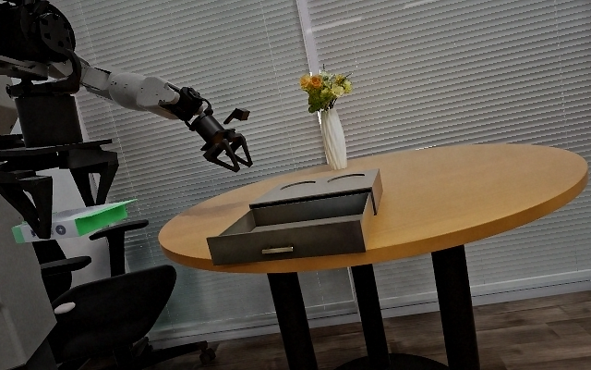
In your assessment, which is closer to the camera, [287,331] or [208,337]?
[287,331]

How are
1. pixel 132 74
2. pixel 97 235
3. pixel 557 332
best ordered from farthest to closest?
pixel 97 235, pixel 557 332, pixel 132 74

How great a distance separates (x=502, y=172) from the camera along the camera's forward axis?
74.0 cm

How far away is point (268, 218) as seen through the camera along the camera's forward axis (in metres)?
0.689

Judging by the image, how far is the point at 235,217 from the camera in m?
0.846

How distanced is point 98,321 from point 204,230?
66.8cm

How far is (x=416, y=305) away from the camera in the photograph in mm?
1589

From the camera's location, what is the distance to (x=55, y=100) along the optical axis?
1.279 feet

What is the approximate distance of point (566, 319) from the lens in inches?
53.59

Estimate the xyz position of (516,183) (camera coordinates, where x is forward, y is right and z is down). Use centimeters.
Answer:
(64.1, 39.6, -0.2)

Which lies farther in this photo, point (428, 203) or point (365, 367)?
point (365, 367)

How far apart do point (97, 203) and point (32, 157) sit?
0.296 ft

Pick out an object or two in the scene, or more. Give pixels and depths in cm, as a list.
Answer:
- open grey box (315, 230): 48.7 cm
- office chair (86, 329): 111.8 cm
- white vase (332, 130): 122.1 cm

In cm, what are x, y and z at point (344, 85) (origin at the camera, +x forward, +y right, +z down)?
(123.2, 17.0, -34.2)

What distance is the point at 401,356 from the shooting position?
4.373 ft

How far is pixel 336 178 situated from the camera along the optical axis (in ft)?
2.595

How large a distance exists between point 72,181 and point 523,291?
2055 millimetres

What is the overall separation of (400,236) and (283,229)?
16.6cm
